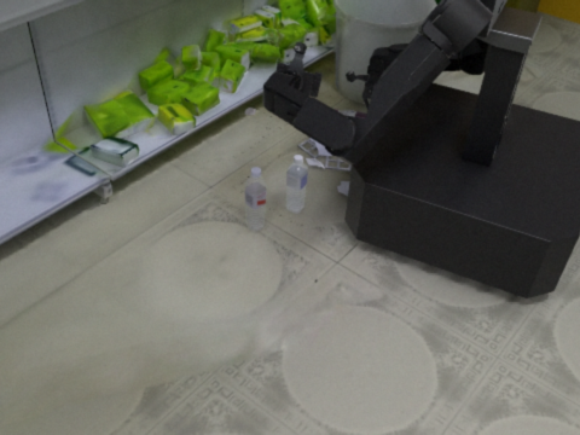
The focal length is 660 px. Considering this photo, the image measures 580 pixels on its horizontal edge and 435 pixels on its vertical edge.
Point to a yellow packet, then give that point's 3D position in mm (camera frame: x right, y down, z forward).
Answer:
[239, 30], at (-184, -684, 2433)

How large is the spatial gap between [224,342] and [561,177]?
3.339 feet

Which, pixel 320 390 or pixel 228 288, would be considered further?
pixel 228 288

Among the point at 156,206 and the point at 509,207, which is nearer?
the point at 509,207

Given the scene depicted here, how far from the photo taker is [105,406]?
151.9cm

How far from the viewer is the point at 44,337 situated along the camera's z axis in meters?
1.655

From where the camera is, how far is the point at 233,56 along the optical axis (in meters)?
2.371

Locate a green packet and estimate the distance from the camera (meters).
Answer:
(116, 121), 2.067 meters

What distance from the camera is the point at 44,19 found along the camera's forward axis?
1.853m

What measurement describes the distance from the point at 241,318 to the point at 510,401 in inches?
27.09

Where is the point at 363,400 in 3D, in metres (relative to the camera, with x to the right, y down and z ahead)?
(0.172, 0.430, 1.567)

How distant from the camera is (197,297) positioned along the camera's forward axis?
1779 mm

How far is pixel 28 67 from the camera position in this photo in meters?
1.888

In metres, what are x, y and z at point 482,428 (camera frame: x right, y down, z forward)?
(0.440, 0.482, 1.529)

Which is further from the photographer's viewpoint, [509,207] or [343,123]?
[509,207]

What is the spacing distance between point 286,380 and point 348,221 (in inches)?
21.50

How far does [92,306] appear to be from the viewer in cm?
173.8

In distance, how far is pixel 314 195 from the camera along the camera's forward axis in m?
2.126

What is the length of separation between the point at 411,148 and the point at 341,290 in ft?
1.500
